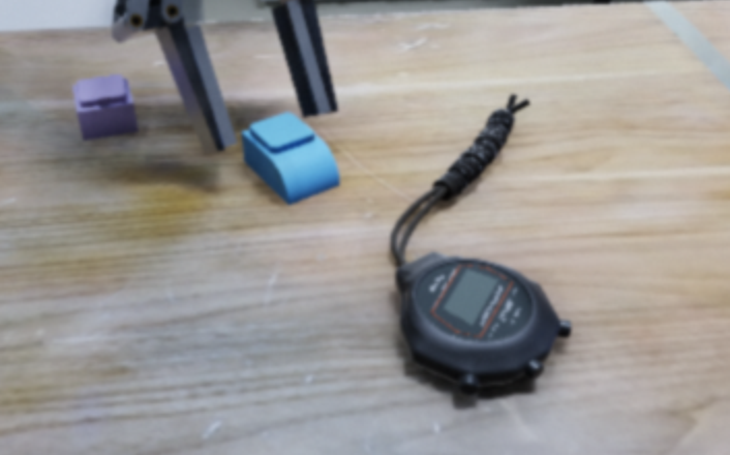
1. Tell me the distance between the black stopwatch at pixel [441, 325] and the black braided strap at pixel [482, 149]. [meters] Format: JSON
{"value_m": 0.134}
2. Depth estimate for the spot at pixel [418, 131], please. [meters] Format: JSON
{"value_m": 0.442}
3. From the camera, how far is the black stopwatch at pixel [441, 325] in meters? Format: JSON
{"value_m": 0.299}
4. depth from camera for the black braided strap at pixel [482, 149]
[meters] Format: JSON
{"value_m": 0.403}
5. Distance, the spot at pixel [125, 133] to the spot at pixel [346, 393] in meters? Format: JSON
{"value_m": 0.225}
